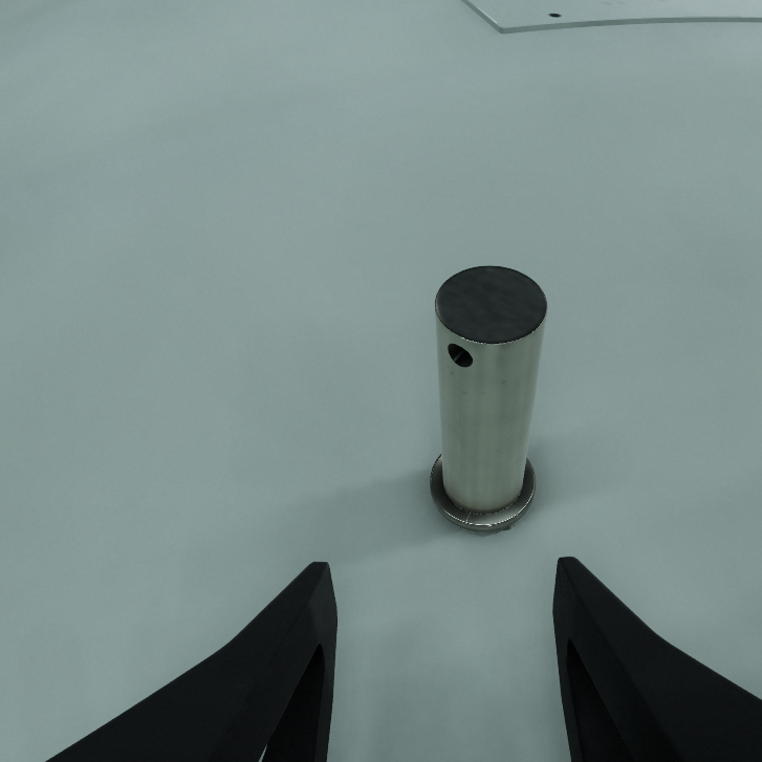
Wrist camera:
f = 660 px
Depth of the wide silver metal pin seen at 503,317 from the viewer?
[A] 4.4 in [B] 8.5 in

[A] 4.4 in

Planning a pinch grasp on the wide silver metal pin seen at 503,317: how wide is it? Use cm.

1.8 cm

